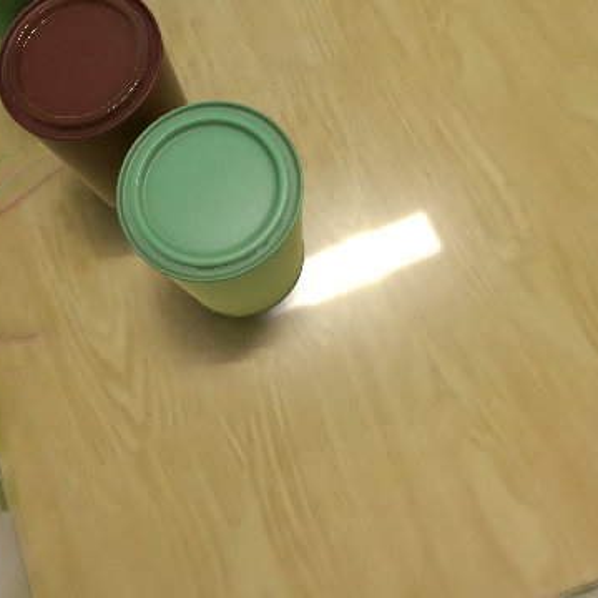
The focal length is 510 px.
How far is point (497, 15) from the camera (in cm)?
41.8
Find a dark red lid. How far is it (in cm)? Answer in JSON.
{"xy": [62, 45], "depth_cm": 30.3}
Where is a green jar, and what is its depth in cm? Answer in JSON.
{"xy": [235, 289], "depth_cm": 30.0}
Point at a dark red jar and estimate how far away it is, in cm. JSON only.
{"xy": [158, 97], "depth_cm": 30.3}
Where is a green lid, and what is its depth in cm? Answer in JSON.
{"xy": [205, 191], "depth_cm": 27.6}
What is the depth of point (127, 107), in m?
0.292
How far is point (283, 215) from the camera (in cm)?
26.6
